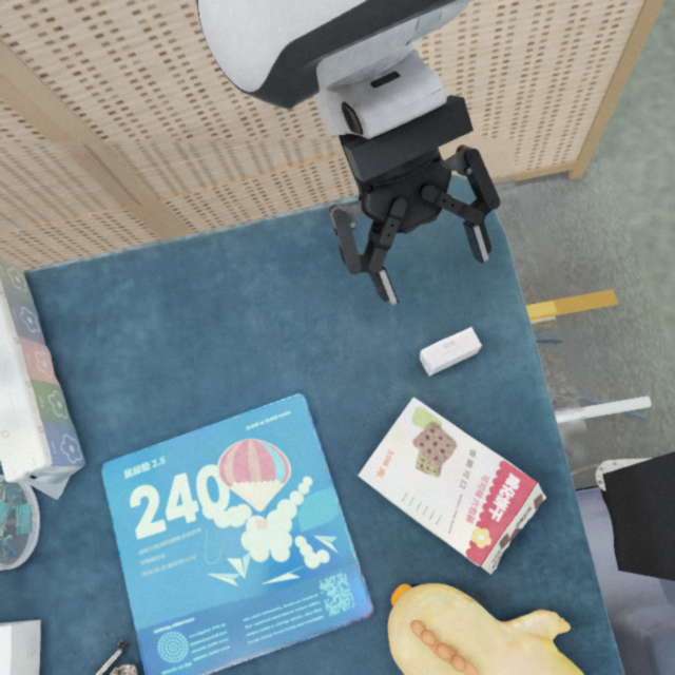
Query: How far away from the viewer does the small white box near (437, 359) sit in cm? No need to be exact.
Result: About 70 cm
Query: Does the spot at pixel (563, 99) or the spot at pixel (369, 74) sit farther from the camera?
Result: The spot at pixel (563, 99)
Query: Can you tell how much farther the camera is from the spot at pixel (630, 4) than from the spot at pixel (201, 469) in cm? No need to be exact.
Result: About 35 cm
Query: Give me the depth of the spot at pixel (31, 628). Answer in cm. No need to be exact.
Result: About 68 cm
